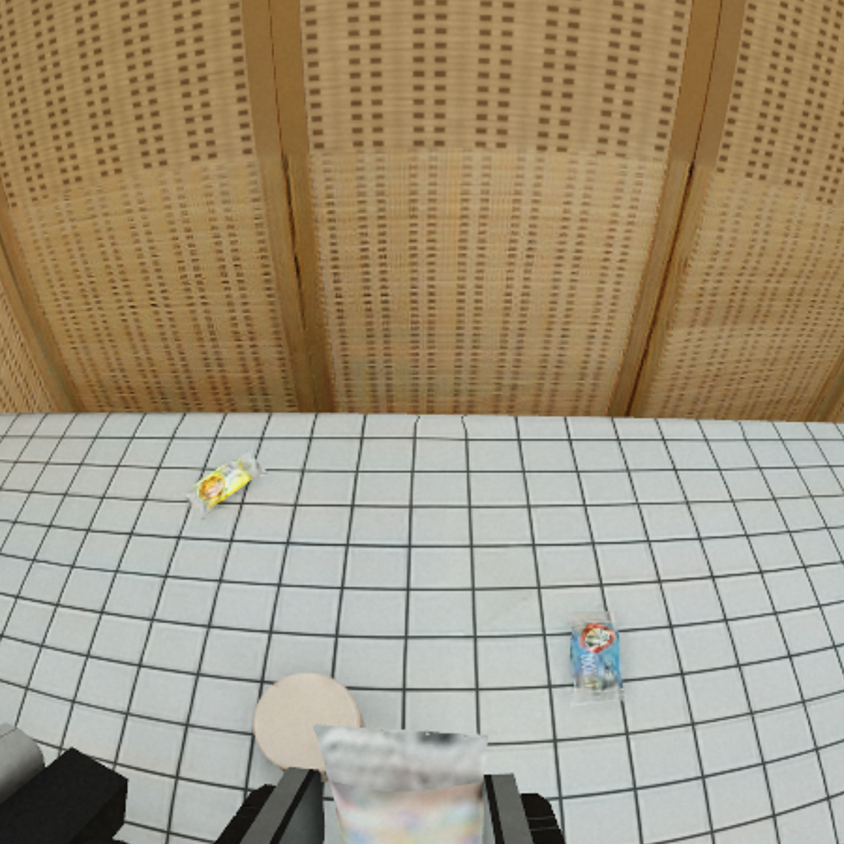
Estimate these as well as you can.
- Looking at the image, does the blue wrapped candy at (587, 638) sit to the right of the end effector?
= Yes
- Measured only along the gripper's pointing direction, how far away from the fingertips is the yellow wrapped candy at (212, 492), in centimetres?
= 32.7
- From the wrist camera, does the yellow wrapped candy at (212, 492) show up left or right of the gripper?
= left
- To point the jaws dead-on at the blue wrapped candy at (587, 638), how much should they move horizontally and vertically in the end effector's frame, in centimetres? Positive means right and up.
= 10.7, -2.4
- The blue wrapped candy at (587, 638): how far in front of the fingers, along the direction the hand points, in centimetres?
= 24.9
